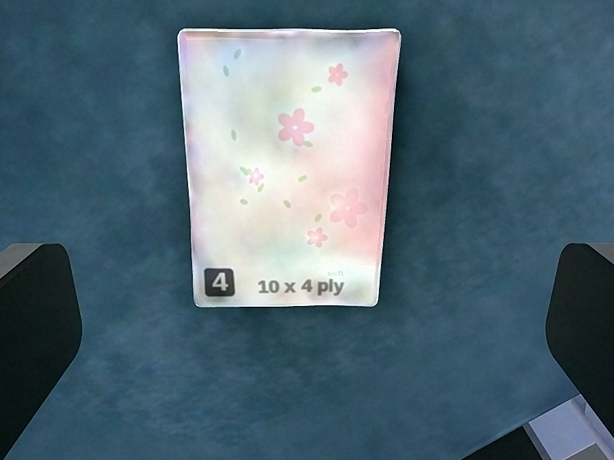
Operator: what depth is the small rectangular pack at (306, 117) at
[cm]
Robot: Approximately 11.8 cm.
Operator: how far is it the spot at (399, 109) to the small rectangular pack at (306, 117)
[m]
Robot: Roughly 0.037 m in a straight line.
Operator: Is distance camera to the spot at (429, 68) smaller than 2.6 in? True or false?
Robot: false
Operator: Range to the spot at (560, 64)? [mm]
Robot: Its depth is about 140 mm.
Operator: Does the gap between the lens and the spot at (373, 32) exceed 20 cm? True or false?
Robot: false
